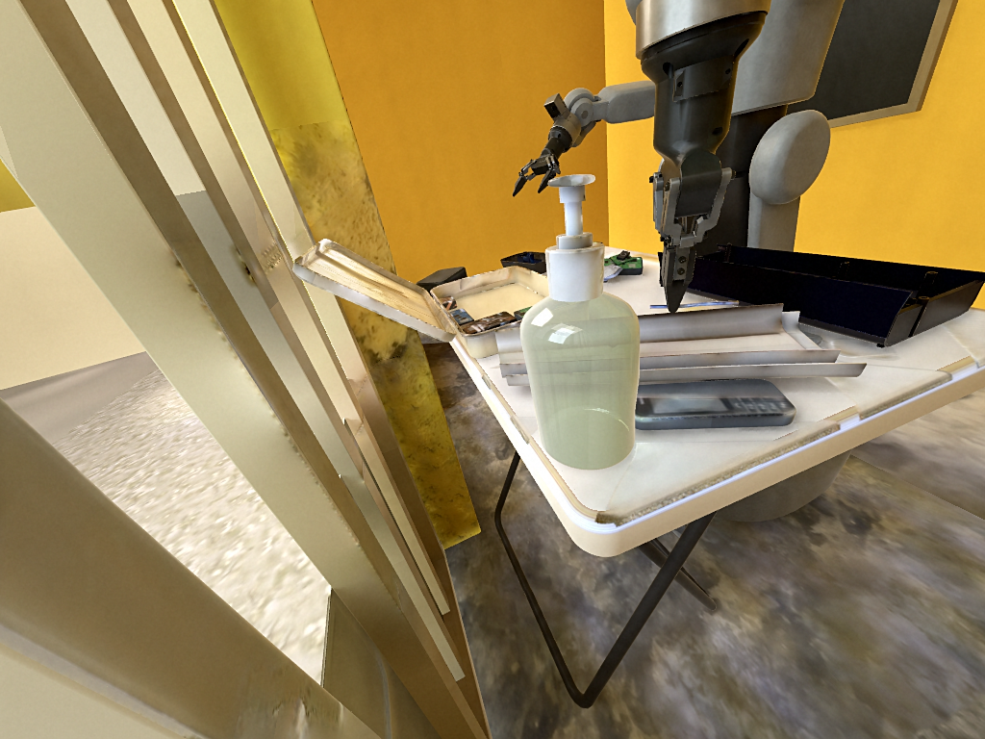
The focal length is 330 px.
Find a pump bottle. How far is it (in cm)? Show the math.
Pixel: (578, 393)
Opposite edges: (529, 380), (638, 380)
Apparent size = 638 − 529 = 109 px
Real size ≈ 7.1 cm
Depth = focal length × real size ÷ apparent size = 330 × 7.1 ÷ 109 = 21.5 cm
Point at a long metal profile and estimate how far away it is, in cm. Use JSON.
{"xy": [701, 344], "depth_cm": 33.4}
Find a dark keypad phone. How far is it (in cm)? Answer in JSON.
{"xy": [666, 405], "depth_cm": 27.8}
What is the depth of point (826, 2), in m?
0.516
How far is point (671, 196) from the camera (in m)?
0.238
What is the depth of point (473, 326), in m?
0.502
